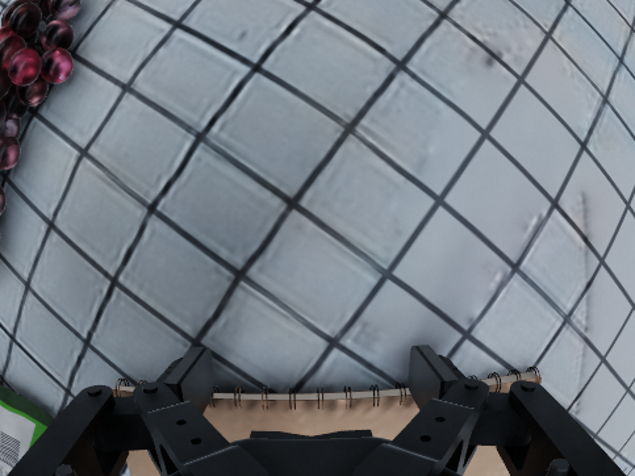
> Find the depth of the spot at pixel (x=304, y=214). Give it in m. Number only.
0.139
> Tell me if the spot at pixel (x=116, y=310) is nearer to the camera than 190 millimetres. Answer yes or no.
yes
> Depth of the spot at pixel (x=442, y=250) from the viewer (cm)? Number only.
14.1
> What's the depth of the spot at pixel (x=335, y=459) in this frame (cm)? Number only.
6.6
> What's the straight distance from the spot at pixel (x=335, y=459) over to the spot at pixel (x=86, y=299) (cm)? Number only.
13.7
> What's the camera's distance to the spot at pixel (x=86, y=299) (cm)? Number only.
13.9
